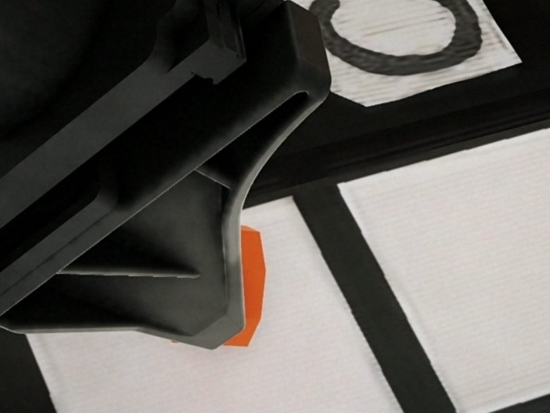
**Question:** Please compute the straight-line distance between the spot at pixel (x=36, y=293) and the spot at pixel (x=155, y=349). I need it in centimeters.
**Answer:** About 8.7 centimetres

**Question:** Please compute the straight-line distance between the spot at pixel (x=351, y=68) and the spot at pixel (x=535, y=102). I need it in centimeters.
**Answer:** About 5.7 centimetres

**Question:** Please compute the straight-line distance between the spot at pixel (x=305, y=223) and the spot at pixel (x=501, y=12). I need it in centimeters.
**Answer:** About 10.7 centimetres

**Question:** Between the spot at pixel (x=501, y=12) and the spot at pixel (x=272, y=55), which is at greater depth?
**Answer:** The spot at pixel (x=501, y=12)

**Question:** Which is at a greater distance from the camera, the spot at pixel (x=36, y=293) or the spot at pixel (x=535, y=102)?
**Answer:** The spot at pixel (x=535, y=102)

